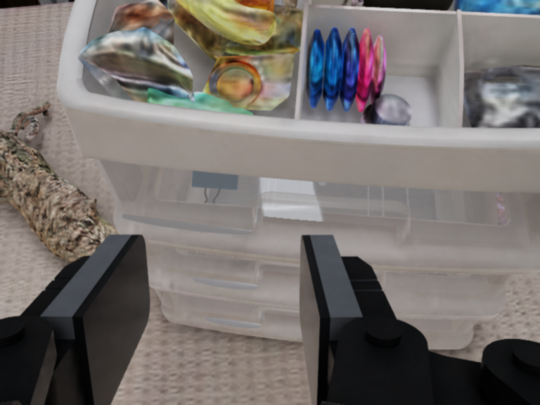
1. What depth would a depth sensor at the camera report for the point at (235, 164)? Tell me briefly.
Its depth is about 20 centimetres.
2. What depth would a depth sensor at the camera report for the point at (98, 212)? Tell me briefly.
Its depth is about 40 centimetres.
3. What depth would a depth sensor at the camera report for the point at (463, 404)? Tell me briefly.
Its depth is about 7 centimetres.
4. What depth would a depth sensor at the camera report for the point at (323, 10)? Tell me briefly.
Its depth is about 20 centimetres.
